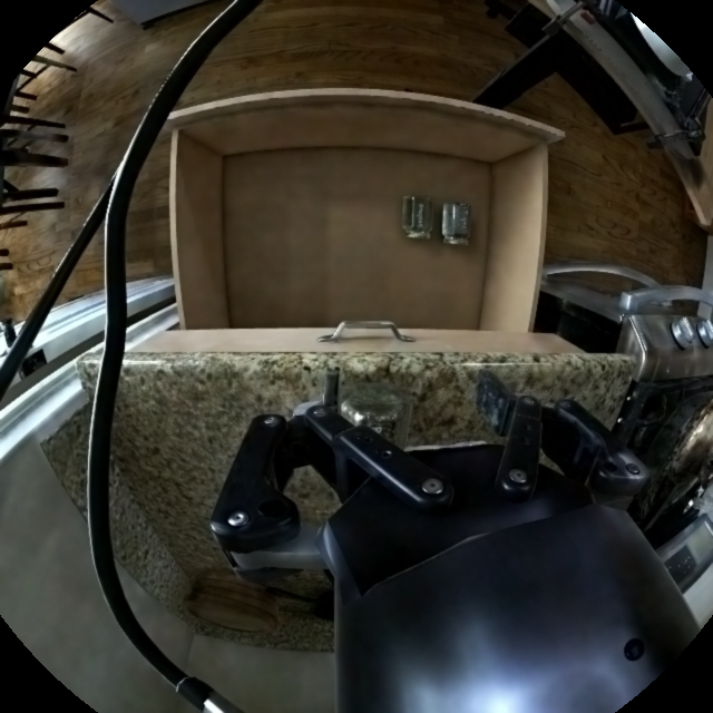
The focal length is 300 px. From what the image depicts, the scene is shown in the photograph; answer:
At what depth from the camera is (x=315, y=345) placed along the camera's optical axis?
367 mm

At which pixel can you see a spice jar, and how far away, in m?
(421, 211), 0.561 m

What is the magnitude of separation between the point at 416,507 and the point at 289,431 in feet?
0.198

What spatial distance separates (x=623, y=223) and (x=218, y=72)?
2.042 metres

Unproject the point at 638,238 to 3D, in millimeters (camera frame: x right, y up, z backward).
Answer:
(1564, 651, -1068)

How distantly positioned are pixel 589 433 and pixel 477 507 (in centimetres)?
6.4

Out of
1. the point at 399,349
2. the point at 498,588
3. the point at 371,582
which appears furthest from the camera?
the point at 399,349

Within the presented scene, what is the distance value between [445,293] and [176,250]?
0.578 metres

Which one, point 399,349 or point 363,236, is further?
point 363,236

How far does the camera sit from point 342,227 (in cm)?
62.5

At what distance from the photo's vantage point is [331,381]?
14.7 centimetres

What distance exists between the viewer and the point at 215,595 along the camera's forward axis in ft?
1.239

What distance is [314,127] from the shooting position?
433mm

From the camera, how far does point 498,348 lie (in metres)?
0.374

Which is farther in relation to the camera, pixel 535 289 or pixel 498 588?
pixel 535 289

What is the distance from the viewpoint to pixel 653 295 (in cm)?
33.1

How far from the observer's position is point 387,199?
0.604 metres

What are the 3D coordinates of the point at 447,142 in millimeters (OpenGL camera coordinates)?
(180, 424, -478)
